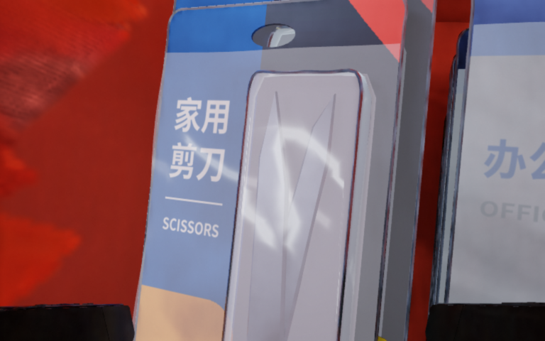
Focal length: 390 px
range the surface at (253, 13) to the surface at (17, 94):
0.09 metres.
distance from camera to the surface at (17, 94):
0.14 metres.
the surface at (39, 23) depth from viewpoint:
0.15 metres.
camera depth of the surface at (432, 245):
0.26 metres.
farther from viewpoint the surface at (80, 150) vs the surface at (253, 13):
The surface at (80, 150).
farther from lens, the surface at (3, 130) or the surface at (132, 217):
The surface at (132, 217).
